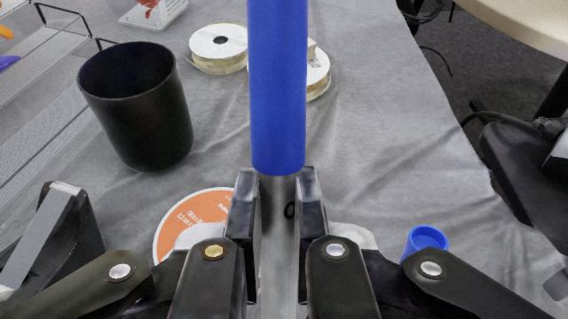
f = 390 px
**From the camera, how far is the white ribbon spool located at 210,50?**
0.489 m

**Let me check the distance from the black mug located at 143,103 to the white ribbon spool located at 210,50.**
0.202 m

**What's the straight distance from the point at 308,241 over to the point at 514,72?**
1.861 m

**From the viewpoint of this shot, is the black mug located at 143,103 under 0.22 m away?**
no

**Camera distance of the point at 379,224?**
0.342 m

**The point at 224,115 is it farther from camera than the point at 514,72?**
no

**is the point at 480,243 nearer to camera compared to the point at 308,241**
no

